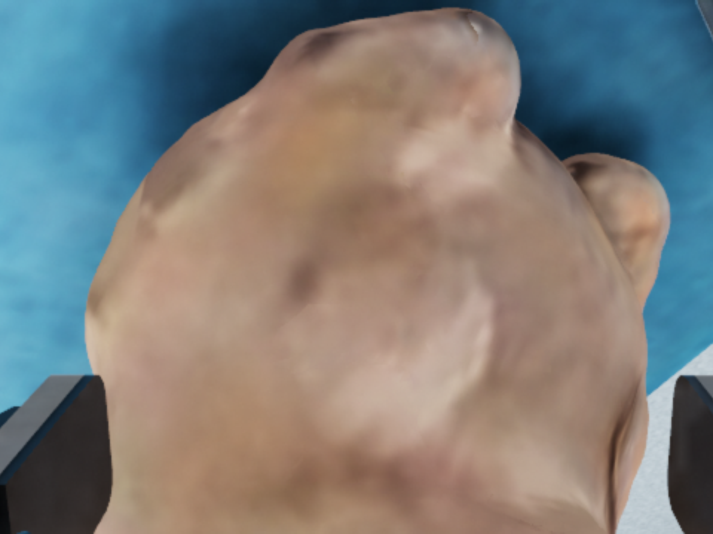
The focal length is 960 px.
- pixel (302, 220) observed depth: 180 millimeters.
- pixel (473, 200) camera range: 189 millimeters.
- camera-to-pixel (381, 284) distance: 177 millimeters.
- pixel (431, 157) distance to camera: 191 millimeters.
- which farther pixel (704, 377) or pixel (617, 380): Pixel (617, 380).
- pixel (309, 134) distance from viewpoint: 189 millimeters.
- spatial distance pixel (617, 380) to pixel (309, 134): 85 millimeters.
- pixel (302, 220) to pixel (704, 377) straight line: 77 millimeters.
